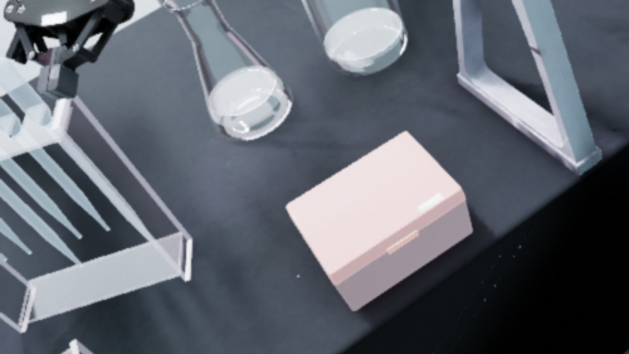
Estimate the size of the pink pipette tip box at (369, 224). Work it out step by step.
Actual span ≈ 11.4 cm
Edge pixels: (318, 259), (447, 173)
Span in pixels = sqrt((447 - 318)^2 + (259 - 173)^2) = 155 px
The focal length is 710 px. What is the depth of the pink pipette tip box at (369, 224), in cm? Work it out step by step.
Distance from the camera = focal length * actual span / span in pixels = 710 * 11.4 / 155 = 52.2 cm
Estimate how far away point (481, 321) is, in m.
0.597
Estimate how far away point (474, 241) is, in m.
0.550
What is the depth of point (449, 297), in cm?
55.2
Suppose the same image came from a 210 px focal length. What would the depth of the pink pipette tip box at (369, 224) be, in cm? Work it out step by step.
Distance from the camera = focal length * actual span / span in pixels = 210 * 11.4 / 155 = 15.4 cm
